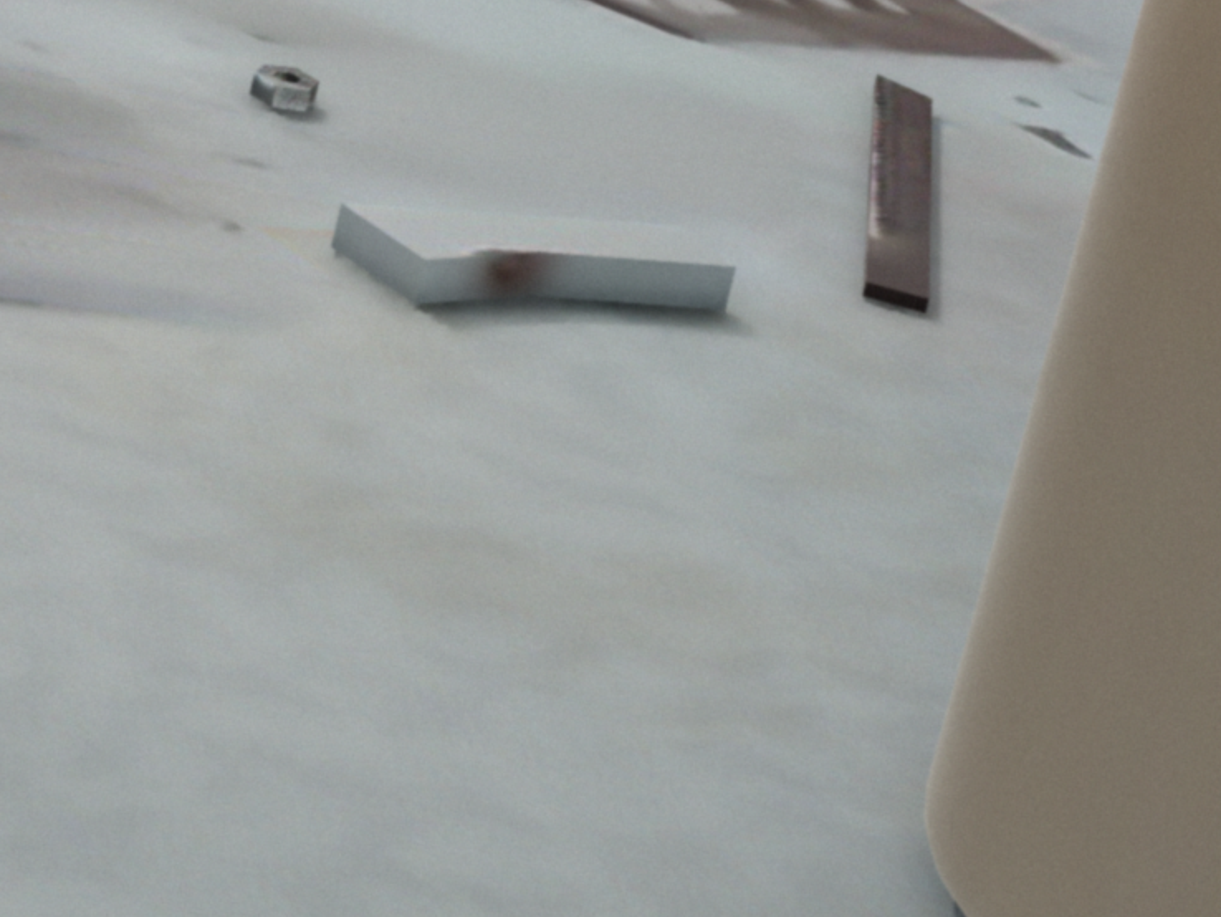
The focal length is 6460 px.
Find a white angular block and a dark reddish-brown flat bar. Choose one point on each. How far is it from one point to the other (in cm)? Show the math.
White angular block: at (599, 272), depth ≈ 162.7 cm
Dark reddish-brown flat bar: at (902, 179), depth ≈ 175.1 cm
Difference in the image plane ≈ 9.3 cm
Depth difference = 175.1 − 162.7 = 12.4 cm
Total distance = √(difference in the image plane² + depth difference²) = √(9.3² + 12.4²) = 15.5 cm
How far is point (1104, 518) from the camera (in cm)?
128.0
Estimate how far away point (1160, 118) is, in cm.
126.6
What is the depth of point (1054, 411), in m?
1.303
